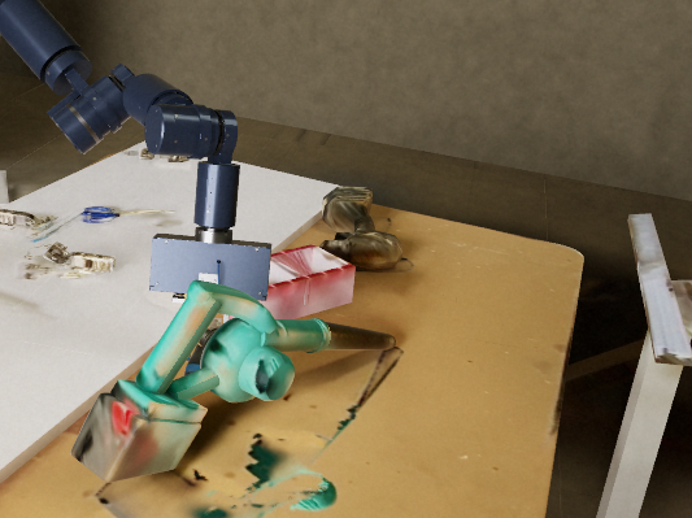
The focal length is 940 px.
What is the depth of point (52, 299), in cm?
144.7
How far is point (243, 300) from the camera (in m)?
1.086
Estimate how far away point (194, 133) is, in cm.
120.6
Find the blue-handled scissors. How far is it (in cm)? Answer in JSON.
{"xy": [108, 210], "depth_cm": 176.4}
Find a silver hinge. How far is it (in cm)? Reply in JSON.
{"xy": [90, 261], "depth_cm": 154.3}
